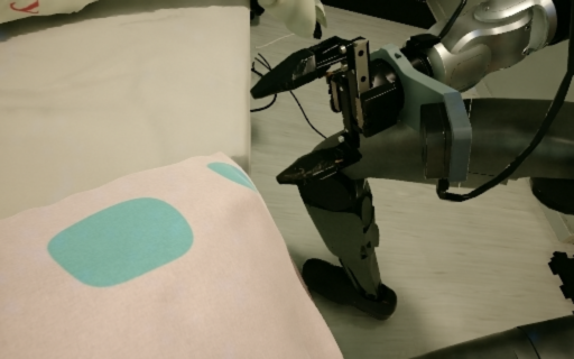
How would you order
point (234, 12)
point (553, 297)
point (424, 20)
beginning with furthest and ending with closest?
point (424, 20)
point (553, 297)
point (234, 12)

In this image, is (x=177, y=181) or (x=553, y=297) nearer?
(x=177, y=181)

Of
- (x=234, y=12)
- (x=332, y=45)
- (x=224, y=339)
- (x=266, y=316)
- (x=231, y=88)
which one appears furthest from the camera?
(x=234, y=12)

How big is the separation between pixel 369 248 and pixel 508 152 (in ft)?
1.03

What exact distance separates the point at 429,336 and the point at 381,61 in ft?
2.29

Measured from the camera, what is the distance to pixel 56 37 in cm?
43.0

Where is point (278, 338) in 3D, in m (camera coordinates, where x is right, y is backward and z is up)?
(-0.004, -0.183, -0.070)

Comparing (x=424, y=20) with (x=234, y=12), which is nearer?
(x=234, y=12)

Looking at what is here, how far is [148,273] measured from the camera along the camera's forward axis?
15.3 cm

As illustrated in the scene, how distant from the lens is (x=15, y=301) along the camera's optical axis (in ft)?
0.45

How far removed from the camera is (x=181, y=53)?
46.8cm

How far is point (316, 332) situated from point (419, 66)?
223 millimetres

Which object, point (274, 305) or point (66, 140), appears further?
point (66, 140)

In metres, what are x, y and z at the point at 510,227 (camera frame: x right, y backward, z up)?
(0.612, -1.127, -0.130)

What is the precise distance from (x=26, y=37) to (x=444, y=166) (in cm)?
41.9

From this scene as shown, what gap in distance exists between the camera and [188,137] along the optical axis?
0.39 meters

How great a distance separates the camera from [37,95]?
1.221ft

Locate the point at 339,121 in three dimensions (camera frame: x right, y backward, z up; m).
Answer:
(0.155, -1.222, 0.171)

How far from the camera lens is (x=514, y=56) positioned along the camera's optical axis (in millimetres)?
361

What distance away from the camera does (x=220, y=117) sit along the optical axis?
41.8 cm

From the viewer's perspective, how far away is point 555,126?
43.4 centimetres

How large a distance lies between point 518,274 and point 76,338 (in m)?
1.12

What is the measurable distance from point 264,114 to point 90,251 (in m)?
1.01
